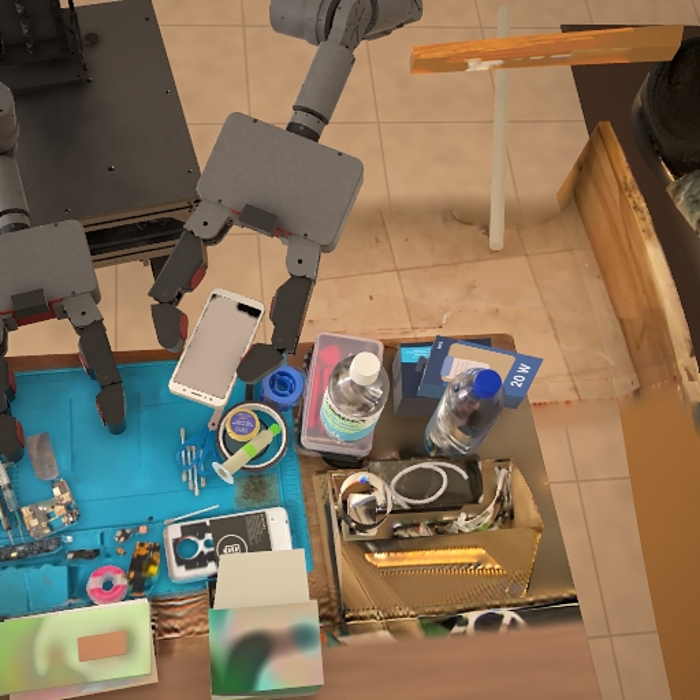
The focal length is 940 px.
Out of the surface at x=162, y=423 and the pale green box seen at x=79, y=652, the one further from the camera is the surface at x=162, y=423.
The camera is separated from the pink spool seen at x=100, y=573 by 111 centimeters.
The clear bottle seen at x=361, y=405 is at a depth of 107 centimeters.
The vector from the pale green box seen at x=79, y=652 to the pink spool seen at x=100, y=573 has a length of 10 centimeters.
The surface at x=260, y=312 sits 115 centimeters from the camera.
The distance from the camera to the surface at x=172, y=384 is 110 centimeters.
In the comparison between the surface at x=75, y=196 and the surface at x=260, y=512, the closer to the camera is the surface at x=260, y=512.
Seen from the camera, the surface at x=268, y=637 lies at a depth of 101 centimeters.
